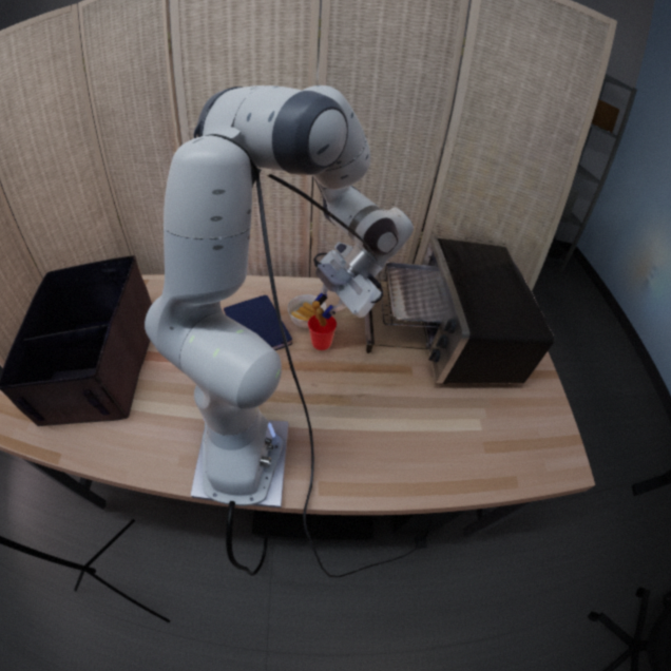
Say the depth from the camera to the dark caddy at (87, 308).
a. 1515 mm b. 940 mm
b. 940 mm
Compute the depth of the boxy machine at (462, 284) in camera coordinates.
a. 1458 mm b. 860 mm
b. 860 mm
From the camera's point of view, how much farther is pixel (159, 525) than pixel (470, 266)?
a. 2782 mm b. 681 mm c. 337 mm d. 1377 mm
c. 337 mm
